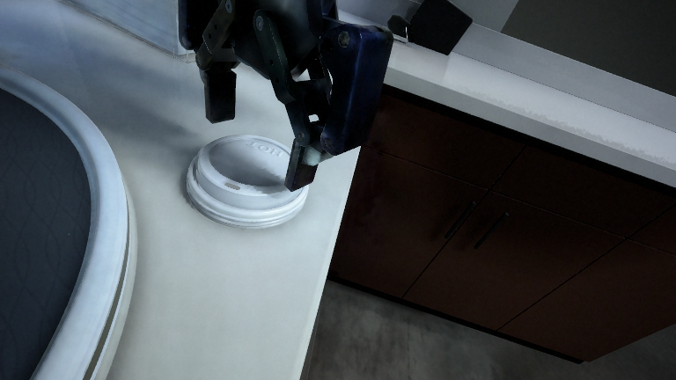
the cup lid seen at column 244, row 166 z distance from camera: 21.2 cm
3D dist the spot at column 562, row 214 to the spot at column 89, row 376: 101.1 cm
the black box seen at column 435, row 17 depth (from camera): 92.0 cm
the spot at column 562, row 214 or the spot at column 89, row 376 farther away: The spot at column 562, row 214
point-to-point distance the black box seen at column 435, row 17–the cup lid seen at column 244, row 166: 96.7 cm
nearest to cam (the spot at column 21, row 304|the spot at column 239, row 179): The spot at column 21, row 304
